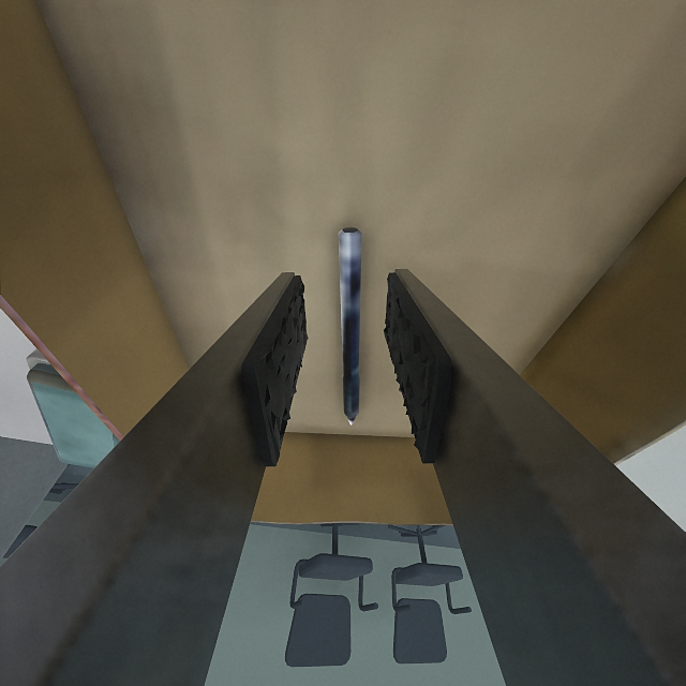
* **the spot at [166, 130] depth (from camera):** 0.099 meters
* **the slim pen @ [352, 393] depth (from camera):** 0.184 meters
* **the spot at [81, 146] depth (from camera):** 0.095 meters
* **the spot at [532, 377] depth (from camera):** 0.180 meters
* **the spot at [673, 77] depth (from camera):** 0.091 meters
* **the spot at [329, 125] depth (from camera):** 0.099 meters
